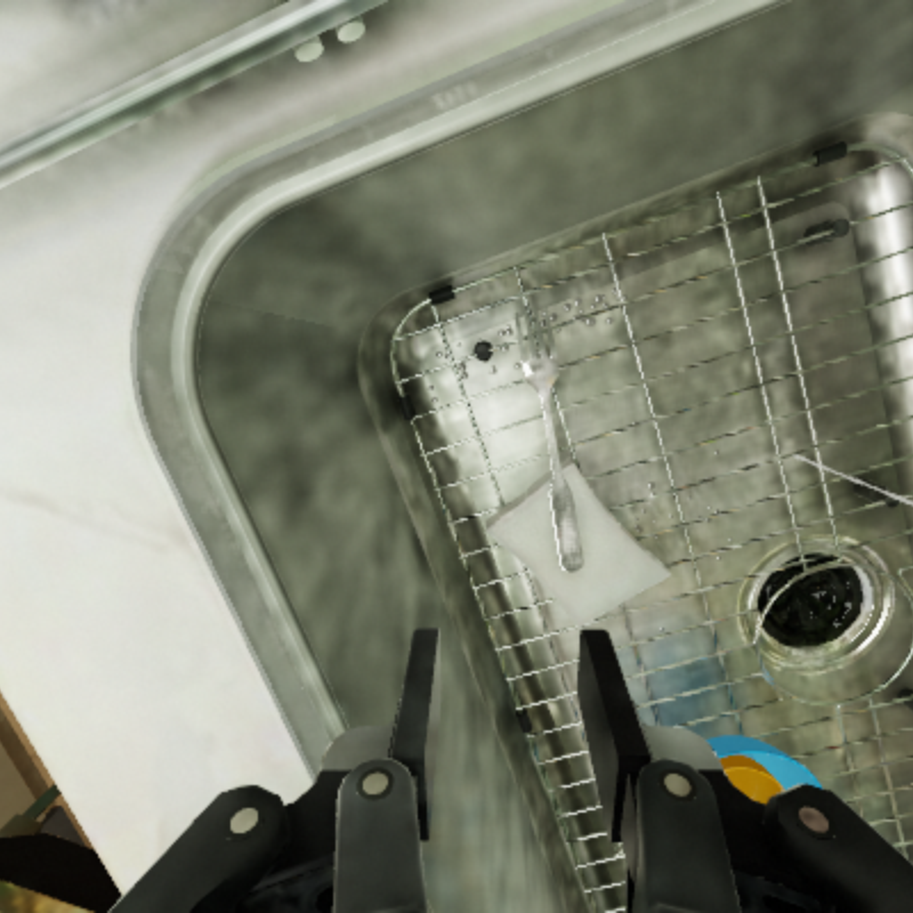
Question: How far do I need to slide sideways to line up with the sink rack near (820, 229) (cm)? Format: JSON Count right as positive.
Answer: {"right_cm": 21.5}

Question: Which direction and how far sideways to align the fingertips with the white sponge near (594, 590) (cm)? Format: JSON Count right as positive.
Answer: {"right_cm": 7.4}

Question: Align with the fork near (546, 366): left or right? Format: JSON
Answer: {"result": "right"}

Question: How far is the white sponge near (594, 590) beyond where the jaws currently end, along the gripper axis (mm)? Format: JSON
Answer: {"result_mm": 215}

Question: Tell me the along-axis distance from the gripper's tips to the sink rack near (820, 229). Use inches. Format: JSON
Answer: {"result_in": 10.7}

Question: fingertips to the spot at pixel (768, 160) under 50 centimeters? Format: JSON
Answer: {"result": true}

